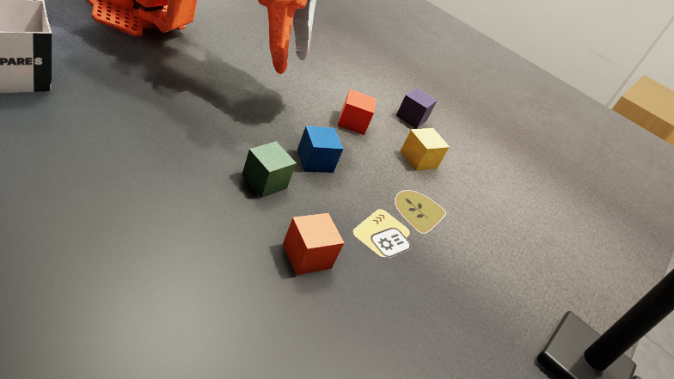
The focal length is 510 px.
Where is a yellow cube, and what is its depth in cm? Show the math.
Location: (428, 151)
Edges: (409, 132), (438, 165)
Size in the image = √((438 - 409)² + (165 - 132)²) = 44 px
Real size ≈ 4.6 cm
Distance = focal length · real size / size in the image = 510 · 4.6 / 44 = 53.3 cm
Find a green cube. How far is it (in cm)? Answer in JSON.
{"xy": [271, 177], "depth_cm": 40.8}
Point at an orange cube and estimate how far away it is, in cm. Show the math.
Location: (323, 239)
Edges: (308, 215), (318, 270)
Size in the image = √((318 - 308)² + (270 - 215)²) = 56 px
Real size ≈ 4.0 cm
Distance = focal length · real size / size in the image = 510 · 4.0 / 56 = 36.4 cm
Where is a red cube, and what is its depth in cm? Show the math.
Location: (358, 103)
Edges: (350, 130), (363, 94)
Size in the image = √((363 - 350)² + (130 - 94)²) = 38 px
Real size ≈ 4.0 cm
Distance = focal length · real size / size in the image = 510 · 4.0 / 38 = 53.7 cm
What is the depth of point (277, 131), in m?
0.496
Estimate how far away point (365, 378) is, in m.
0.320
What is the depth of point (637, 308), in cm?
33.5
